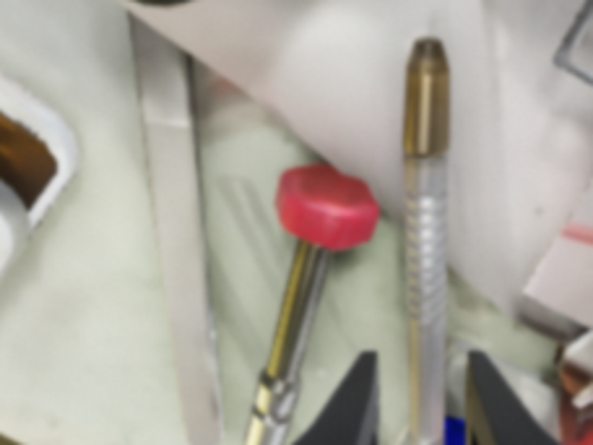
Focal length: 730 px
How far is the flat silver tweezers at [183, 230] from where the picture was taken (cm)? 14.8 cm.
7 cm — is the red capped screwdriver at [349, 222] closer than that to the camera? No.
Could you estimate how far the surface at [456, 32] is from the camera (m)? 0.118 m.
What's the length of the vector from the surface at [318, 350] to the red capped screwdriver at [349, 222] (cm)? 4.7 cm.
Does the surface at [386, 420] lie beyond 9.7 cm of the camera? Yes.
